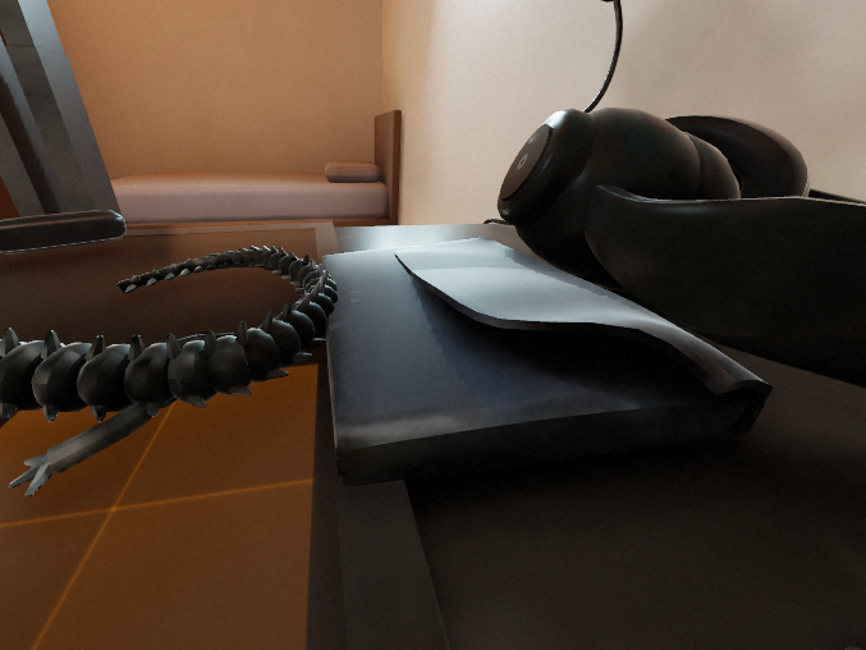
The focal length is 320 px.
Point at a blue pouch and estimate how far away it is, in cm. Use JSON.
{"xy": [586, 356], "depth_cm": 8.7}
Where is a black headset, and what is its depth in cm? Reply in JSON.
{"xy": [771, 266], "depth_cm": 8.4}
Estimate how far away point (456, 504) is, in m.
0.068
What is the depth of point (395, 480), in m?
0.068
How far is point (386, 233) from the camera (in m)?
0.250
